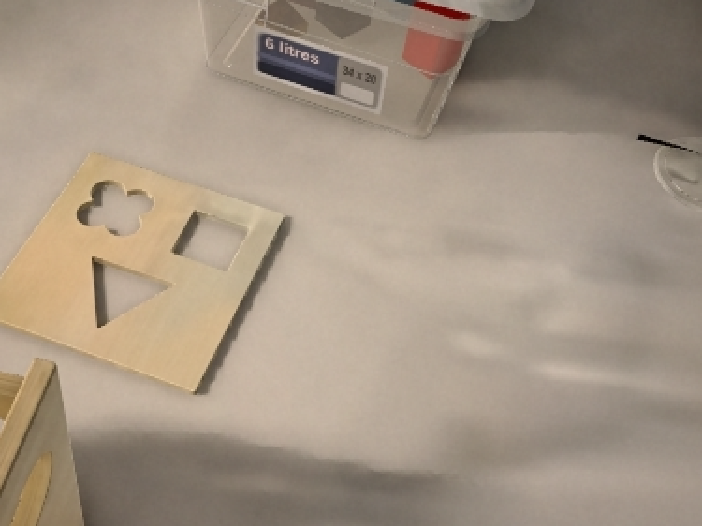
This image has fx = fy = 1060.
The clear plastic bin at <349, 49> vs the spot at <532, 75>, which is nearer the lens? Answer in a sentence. It looks like the clear plastic bin at <349, 49> is nearer.
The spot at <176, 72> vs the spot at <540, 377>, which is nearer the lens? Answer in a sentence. It looks like the spot at <540, 377> is nearer.
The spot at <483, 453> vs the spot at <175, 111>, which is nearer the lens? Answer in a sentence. It looks like the spot at <483, 453> is nearer.
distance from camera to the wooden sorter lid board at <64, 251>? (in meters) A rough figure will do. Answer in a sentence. I'd estimate 0.60 meters.
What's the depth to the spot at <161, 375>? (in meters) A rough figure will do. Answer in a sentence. It's roughly 0.55 meters from the lens.
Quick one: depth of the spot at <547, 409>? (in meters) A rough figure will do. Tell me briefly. 0.57 meters, roughly.
